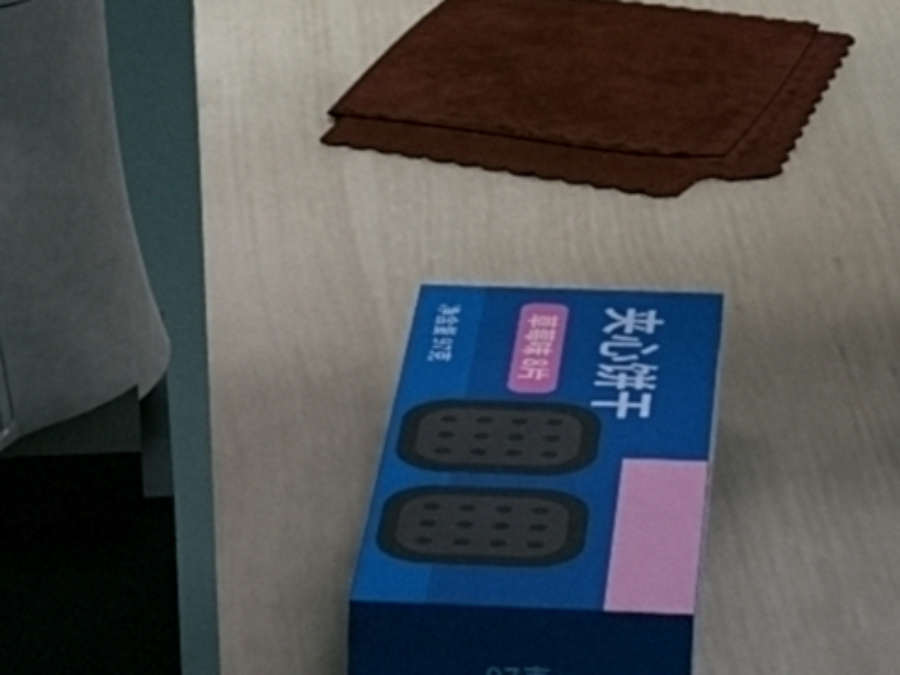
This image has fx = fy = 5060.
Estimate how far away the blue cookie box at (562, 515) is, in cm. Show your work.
Actual span ≈ 9.8 cm
Edge pixels: (370, 506), (708, 523)
Span in pixels = √((708 - 370)² + (523 - 506)²) = 338 px
Distance from the camera = focal length · actual span / span in pixels = 5060 · 9.8 / 338 = 146.7 cm
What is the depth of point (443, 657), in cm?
141.5
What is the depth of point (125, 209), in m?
1.612
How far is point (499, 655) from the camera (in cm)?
141.2
